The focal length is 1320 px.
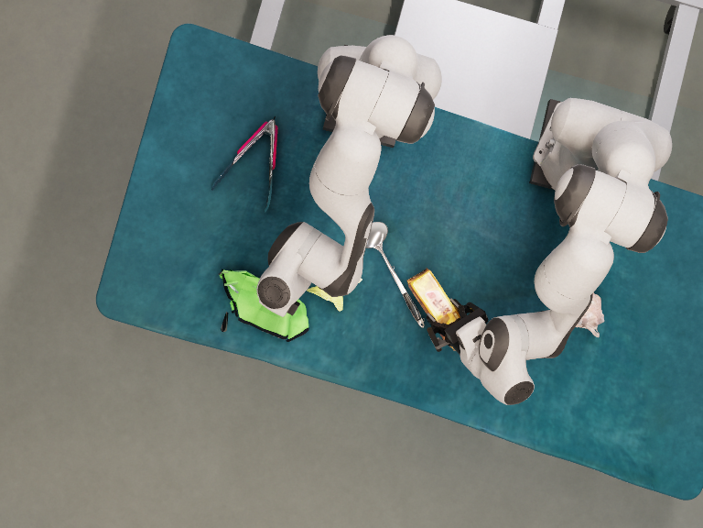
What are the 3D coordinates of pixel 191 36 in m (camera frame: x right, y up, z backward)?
(-0.372, 0.530, -3.066)

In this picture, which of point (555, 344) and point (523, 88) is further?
point (523, 88)

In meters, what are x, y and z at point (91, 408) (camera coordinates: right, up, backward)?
(-0.720, -0.400, -3.653)

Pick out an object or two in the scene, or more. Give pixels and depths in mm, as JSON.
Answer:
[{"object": "silver ladle", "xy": [375, 235], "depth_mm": 3040}, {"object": "yellow snack packet", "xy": [422, 281], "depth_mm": 2960}]

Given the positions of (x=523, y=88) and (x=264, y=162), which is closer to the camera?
(x=264, y=162)

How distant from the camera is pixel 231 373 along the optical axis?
369.5cm

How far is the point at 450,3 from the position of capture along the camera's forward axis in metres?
3.689

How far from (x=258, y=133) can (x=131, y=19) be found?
0.957 m

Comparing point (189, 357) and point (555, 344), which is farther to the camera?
point (189, 357)

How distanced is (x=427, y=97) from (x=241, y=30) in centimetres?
154.6

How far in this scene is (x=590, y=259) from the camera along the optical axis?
242.1 cm

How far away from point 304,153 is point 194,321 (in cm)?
46.3

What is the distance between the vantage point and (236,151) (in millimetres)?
3042

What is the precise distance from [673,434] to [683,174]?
3.540 ft

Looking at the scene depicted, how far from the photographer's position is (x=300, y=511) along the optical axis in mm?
3666

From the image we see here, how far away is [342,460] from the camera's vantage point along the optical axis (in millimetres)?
3692

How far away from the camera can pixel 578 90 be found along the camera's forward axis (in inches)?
152.61

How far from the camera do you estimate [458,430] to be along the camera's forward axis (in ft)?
12.232
